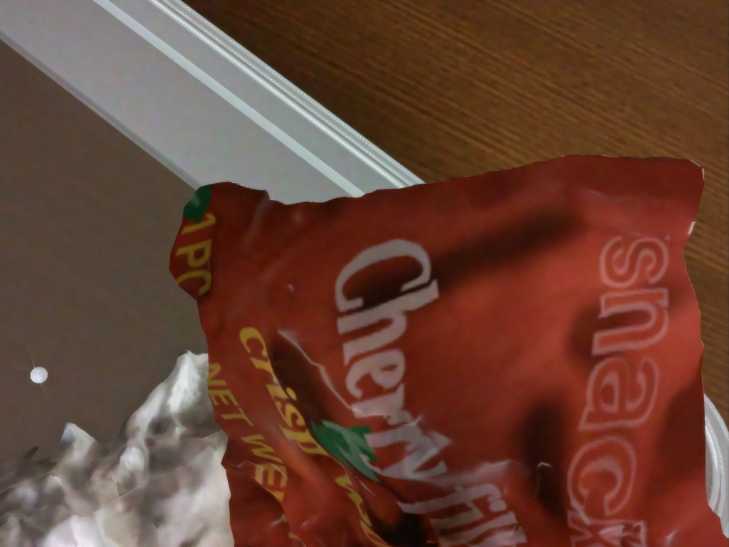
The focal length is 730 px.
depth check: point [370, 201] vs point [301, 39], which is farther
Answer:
point [301, 39]
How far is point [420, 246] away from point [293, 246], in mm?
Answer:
13
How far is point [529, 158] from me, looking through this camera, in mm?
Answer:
263
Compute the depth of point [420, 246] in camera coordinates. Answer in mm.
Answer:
72
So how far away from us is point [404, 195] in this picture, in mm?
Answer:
72
